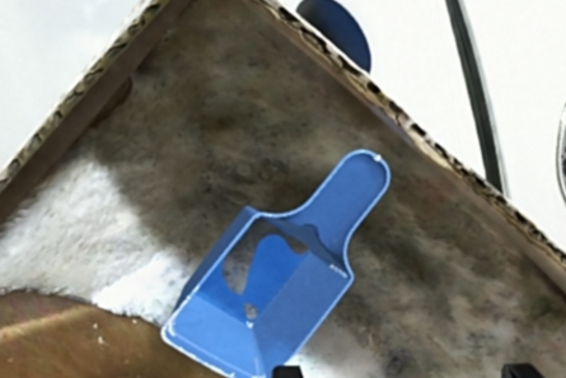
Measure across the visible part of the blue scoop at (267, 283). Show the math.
Real size ≈ 12.9 cm
Edges: (205, 365), (369, 151)
Size in the image = √((369 - 205)² + (365 - 151)²) = 270 px
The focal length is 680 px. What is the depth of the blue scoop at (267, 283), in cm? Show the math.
Distance = focal length · real size / size in the image = 680 · 12.9 / 270 = 32.5 cm
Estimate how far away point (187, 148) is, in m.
0.320
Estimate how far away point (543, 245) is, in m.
0.196
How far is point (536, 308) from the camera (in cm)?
33.9
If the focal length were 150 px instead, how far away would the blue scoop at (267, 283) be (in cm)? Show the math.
Distance = focal length · real size / size in the image = 150 · 12.9 / 270 = 7.2 cm
